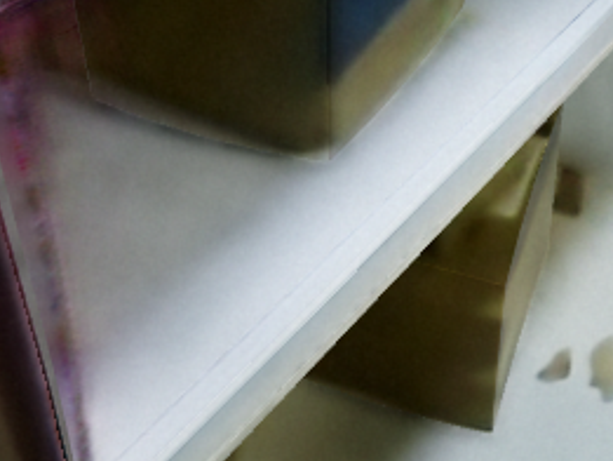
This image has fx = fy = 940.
[INFO] depth of pixel x=102, y=90 (centimeters): 54
[INFO] pixel x=466, y=309/pixel x=294, y=123 farther from lens: pixel x=466, y=309
[INFO] lens-to-pixel x=452, y=313 distance (centimeters): 81
[INFO] larger camera distance pixel x=45, y=415 or pixel x=414, y=408: pixel x=414, y=408
[INFO] depth to pixel x=423, y=34 (centimeters): 56
[INFO] point-to-point distance pixel x=466, y=309–pixel x=423, y=34 (centimeters): 31
[INFO] spatial distance pixel x=294, y=123 to pixel x=45, y=415 (centimeters): 27
